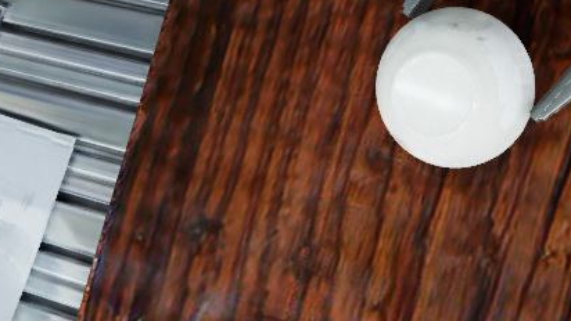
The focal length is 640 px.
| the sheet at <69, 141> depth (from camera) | 0.504 m |
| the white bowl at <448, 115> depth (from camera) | 0.358 m |
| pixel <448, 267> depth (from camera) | 0.413 m |
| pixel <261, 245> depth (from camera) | 0.451 m |
